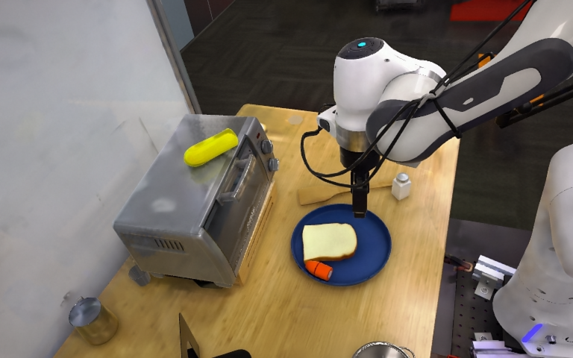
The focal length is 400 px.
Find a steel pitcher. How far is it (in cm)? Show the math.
Pixel: (91, 328)
Endpoints: (76, 303), (111, 338)
Size in pixels = √((111 - 76)² + (338 - 303)²) = 49 px
True size ≈ 10.9 cm
Distance = focal length × true size / size in pixels = 400 × 10.9 / 49 = 89.0 cm
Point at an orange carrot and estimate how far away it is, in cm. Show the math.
Pixel: (318, 266)
Endpoints: (305, 264), (331, 274)
Size in pixels = √((331 - 305)² + (274 - 264)²) = 28 px
True size ≈ 6.4 cm
Distance = focal length × true size / size in pixels = 400 × 6.4 / 28 = 91.4 cm
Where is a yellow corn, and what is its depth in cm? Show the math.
Pixel: (195, 154)
Endpoints: (184, 161), (236, 135)
Size in pixels = √((236 - 184)² + (161 - 135)²) = 58 px
True size ≈ 13.1 cm
Distance = focal length × true size / size in pixels = 400 × 13.1 / 58 = 90.3 cm
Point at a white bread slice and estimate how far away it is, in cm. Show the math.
Pixel: (341, 239)
Endpoints: (303, 244), (357, 240)
Size in pixels = √((357 - 303)² + (244 - 240)²) = 54 px
True size ≈ 13.3 cm
Distance = focal length × true size / size in pixels = 400 × 13.3 / 54 = 98.5 cm
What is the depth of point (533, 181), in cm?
214.8
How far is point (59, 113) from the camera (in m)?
0.867
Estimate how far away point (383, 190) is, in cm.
112.2
